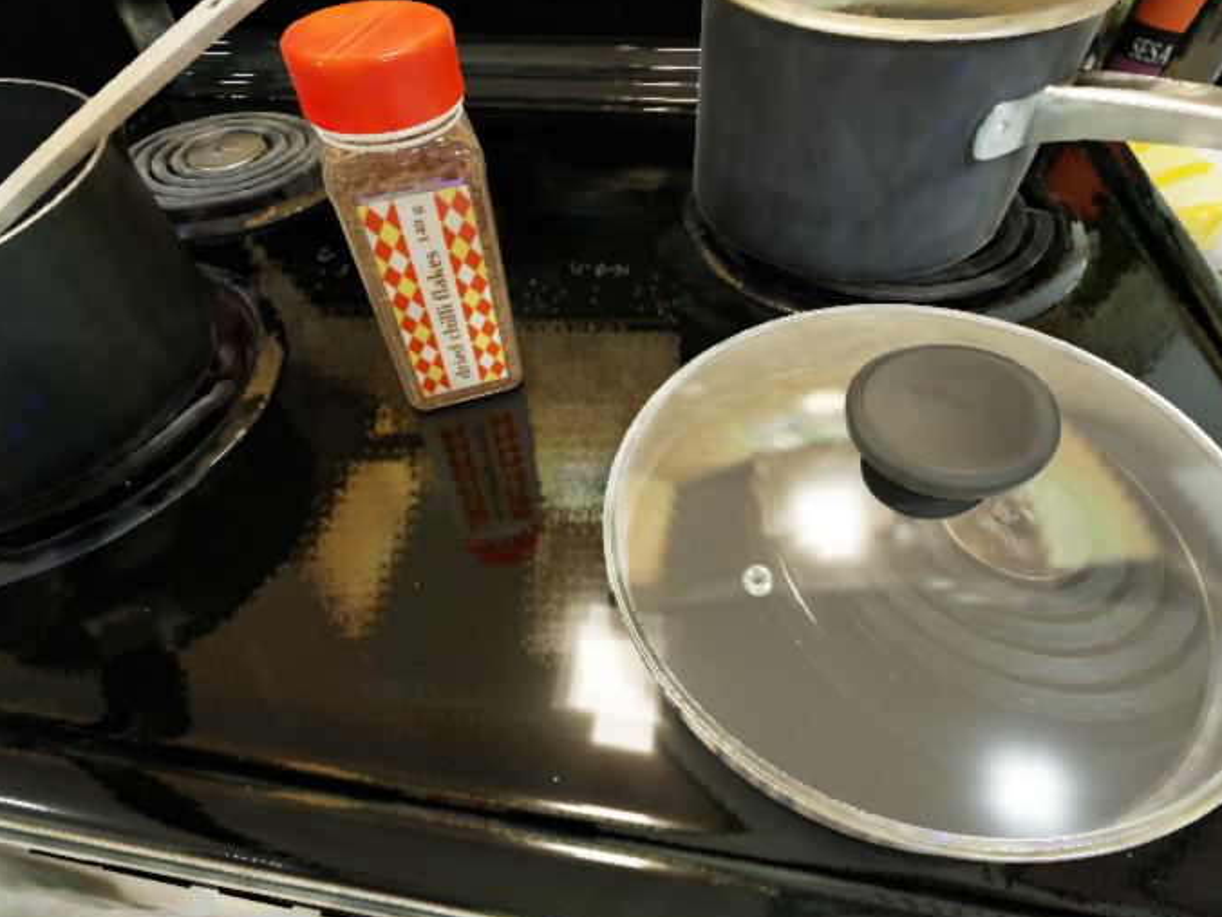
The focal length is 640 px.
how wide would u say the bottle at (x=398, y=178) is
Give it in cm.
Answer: 5.5 centimetres
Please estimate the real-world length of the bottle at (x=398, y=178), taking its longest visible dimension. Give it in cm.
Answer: 11.9 centimetres
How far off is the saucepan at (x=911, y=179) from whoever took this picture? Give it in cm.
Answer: 28.2 centimetres
